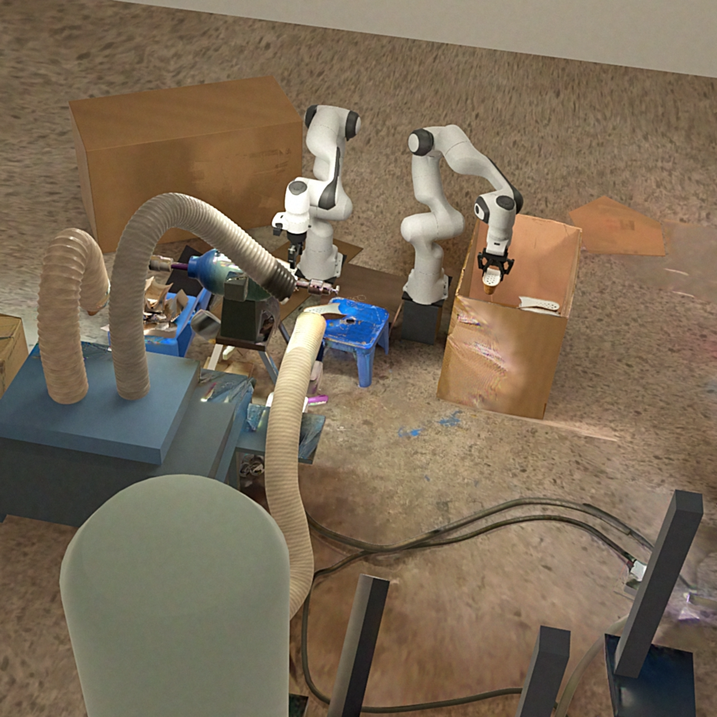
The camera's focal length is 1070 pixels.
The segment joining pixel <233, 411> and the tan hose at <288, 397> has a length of 0.20 m.
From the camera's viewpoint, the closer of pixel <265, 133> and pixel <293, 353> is pixel <293, 353>.
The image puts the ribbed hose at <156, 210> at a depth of 3.25 m.
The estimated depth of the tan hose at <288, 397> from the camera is 3.52 m.
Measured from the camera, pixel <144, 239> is 3.21 m away.
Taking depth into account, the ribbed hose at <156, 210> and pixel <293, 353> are 0.69 m apart.
